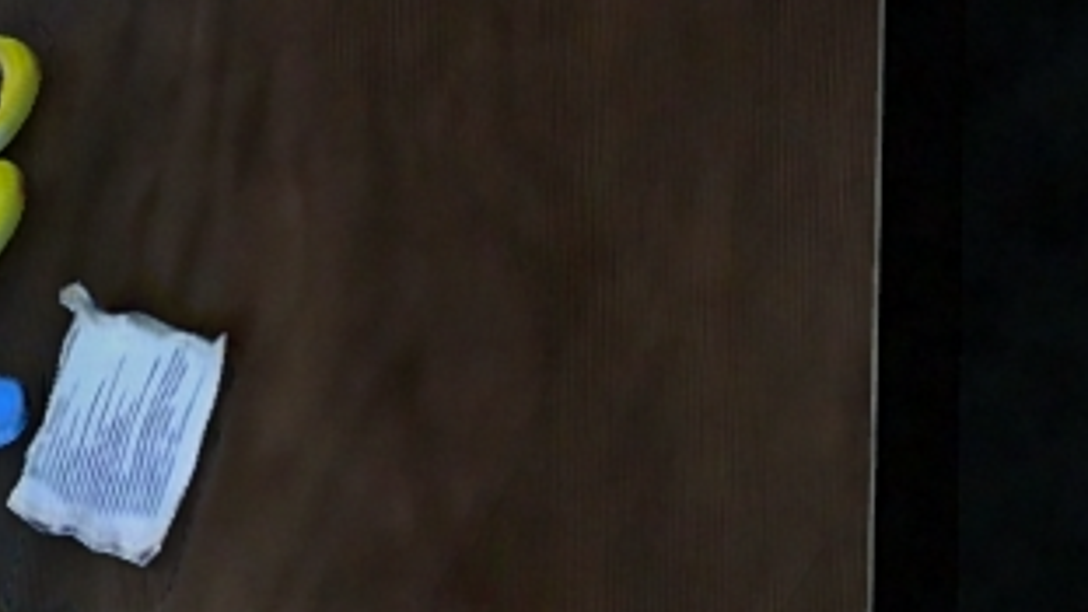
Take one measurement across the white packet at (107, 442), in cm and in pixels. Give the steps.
Actual size ≈ 4.2 cm
Opposite edges: (79, 537), (146, 315)
Size in pixels = √((146 - 79)² + (537 - 315)²) = 232 px
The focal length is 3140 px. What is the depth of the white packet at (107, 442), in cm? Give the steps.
Depth = focal length · actual size / size in pixels = 3140 · 4.2 / 232 = 56.8 cm
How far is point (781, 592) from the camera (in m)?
0.443
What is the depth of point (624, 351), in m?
0.478
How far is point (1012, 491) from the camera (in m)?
1.351
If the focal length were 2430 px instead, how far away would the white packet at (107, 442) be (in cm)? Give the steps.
Depth = focal length · actual size / size in pixels = 2430 · 4.2 / 232 = 44.0 cm
